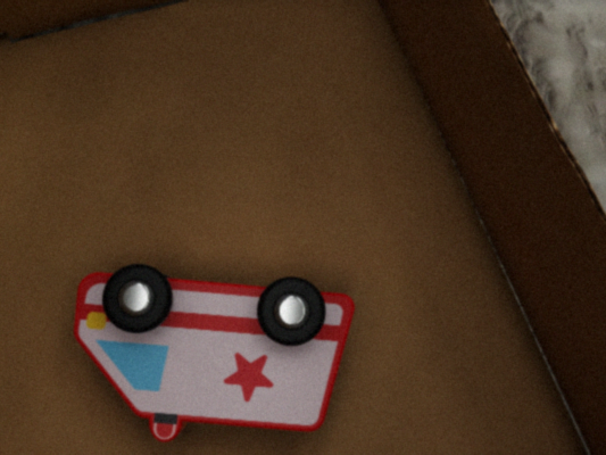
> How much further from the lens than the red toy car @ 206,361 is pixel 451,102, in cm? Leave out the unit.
3.6
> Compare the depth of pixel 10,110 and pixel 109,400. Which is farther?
pixel 10,110
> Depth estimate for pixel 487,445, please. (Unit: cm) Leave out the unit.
19.3
